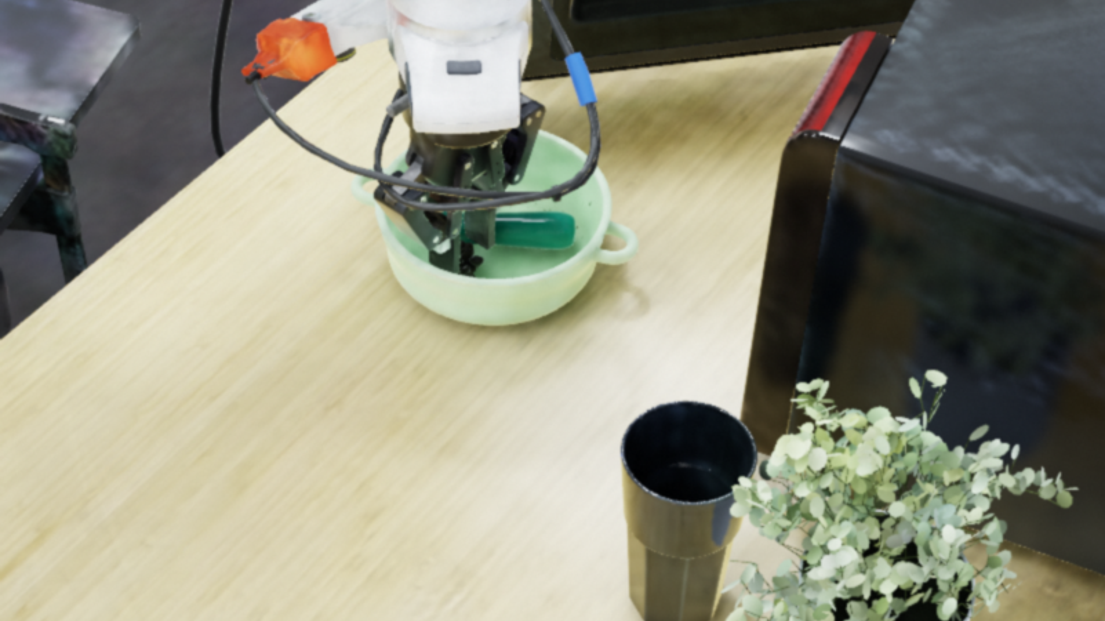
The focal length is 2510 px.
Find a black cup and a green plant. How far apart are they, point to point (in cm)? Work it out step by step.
Black cup: at (690, 518), depth ≈ 139.1 cm
Green plant: at (886, 591), depth ≈ 131.2 cm
Offset across the image ≈ 10.6 cm
Depth offset = 139.1 - 131.2 = 7.9 cm
Straight-line distance = sqrt(offset across the image^2 + depth offset^2) = sqrt(10.6^2 + 7.9^2) = 13.2 cm
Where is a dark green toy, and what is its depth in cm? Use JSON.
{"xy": [512, 231], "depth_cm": 169.0}
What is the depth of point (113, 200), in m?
2.89
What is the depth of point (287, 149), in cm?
176.9
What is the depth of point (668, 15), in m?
1.78
